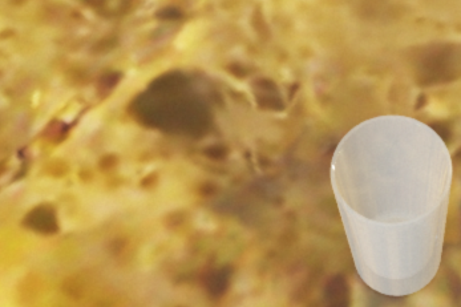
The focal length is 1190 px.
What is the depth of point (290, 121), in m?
0.816
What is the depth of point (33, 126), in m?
0.818
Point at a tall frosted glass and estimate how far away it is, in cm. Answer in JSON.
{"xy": [391, 189], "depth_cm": 73.8}
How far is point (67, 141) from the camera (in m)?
0.812
